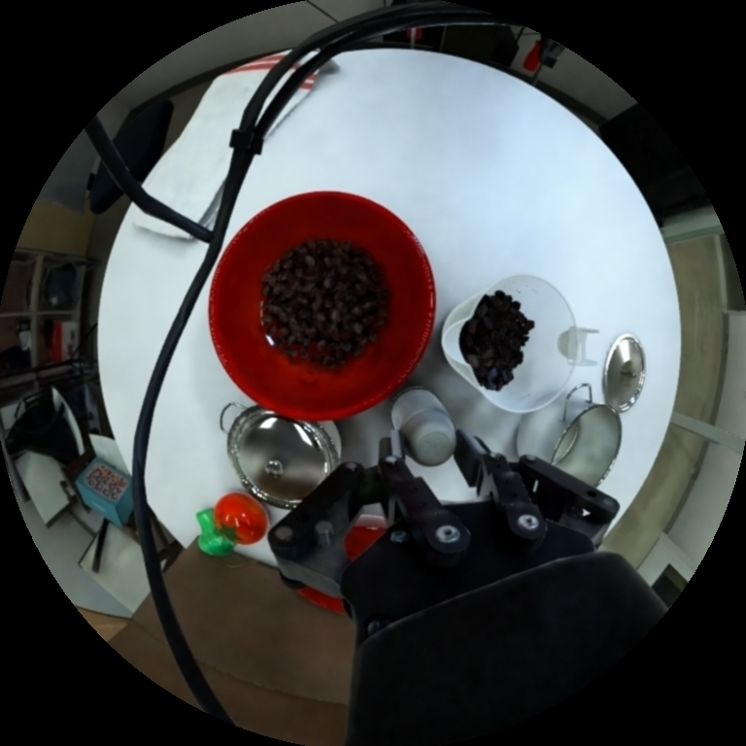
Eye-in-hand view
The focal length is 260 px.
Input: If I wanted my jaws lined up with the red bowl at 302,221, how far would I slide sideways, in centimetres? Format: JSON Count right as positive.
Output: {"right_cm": -9.0}
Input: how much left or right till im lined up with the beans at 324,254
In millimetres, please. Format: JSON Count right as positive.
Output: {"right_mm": -76}
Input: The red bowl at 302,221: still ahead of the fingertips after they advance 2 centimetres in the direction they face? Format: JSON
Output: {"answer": true}
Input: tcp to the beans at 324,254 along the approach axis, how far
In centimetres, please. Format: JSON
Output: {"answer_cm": 5.8}
